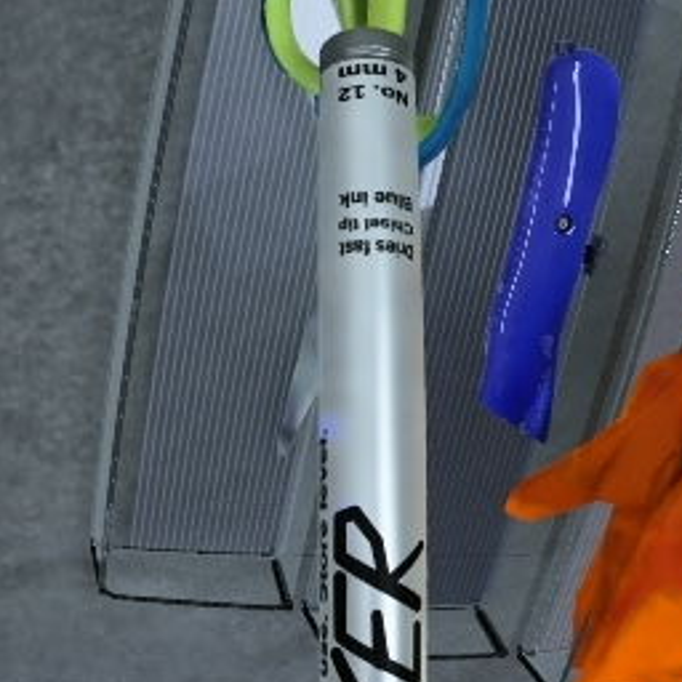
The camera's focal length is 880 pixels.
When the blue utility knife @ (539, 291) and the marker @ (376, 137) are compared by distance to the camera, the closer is the marker.
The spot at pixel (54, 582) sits 326mm from the camera.
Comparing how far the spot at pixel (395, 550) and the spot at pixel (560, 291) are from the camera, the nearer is the spot at pixel (395, 550).
